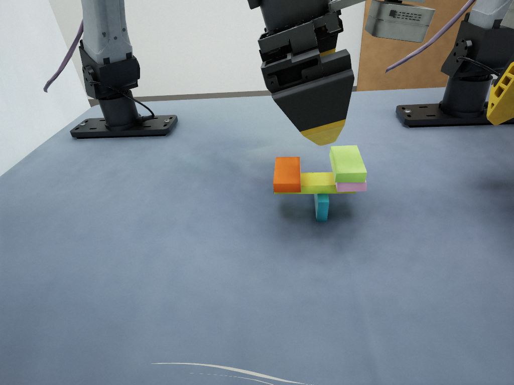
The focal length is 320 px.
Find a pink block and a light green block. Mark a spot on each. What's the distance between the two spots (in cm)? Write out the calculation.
Pink block: at (345, 185), depth ≈ 33.8 cm
Light green block: at (343, 158), depth ≈ 35.2 cm
Difference across the image ≈ 3.0 cm
Depth difference = 35.2 − 33.8 = 1.4 cm
Straight-line distance = √(difference across the image² + depth difference²) = √(3.0² + 1.4²) = 3.3 cm
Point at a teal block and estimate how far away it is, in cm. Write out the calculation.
Location: (323, 209)
Edges: (321, 193), (323, 222)
Apparent span = √((323 − 321)² + (222 − 193)²) = 29 px
Real span ≈ 3.4 cm
Distance = focal length × real span / apparent span = 320 × 3.4 / 29 = 37.5 cm
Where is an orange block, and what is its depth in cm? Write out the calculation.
Location: (283, 166)
Edges: (274, 174), (300, 174)
Apparent span = 300 − 274 = 26 px
Real span ≈ 3.0 cm
Distance = focal length × real span / apparent span = 320 × 3.0 / 26 = 36.9 cm
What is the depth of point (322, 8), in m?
0.25
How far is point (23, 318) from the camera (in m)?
0.29
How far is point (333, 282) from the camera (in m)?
0.30
